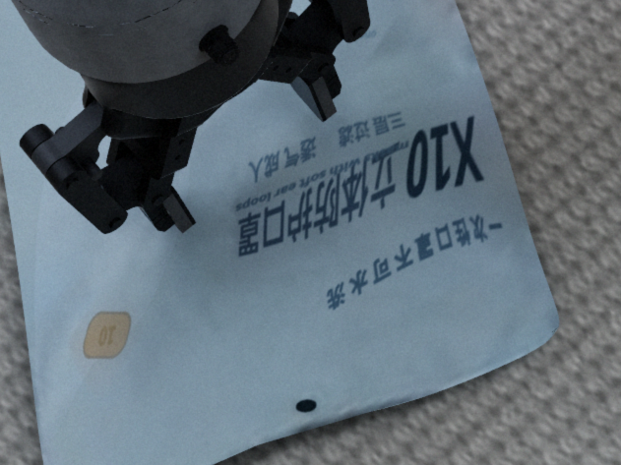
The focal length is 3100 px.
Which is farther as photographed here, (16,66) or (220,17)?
(16,66)

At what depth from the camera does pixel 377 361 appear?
117.5 centimetres

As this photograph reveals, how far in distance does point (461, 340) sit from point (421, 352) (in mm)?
16

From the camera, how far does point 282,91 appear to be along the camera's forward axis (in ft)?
3.99

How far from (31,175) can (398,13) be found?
15.9cm

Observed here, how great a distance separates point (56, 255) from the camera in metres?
1.21

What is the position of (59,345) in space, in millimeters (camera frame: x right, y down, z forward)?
(-97, 44, 1193)

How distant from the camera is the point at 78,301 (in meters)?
1.20

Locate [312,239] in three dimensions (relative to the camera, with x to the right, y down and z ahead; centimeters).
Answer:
(0.1, 0.3, 118.9)

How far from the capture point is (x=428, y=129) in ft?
3.97

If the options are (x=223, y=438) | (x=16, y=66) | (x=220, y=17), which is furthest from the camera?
(x=16, y=66)

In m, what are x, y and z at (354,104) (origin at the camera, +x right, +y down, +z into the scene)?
(0.017, -0.050, 1.213)

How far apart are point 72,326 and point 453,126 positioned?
168mm

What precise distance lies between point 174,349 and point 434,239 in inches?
4.27

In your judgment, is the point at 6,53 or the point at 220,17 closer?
the point at 220,17

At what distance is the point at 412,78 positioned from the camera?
3.996ft

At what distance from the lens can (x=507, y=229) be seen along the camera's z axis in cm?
119.1

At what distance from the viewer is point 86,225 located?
3.958 feet

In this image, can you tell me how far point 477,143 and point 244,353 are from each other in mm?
125

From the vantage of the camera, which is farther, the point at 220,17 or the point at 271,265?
the point at 271,265

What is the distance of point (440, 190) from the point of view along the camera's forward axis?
1.20 meters

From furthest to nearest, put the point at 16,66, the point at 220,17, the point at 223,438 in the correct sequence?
1. the point at 16,66
2. the point at 223,438
3. the point at 220,17

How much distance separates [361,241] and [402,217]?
19mm
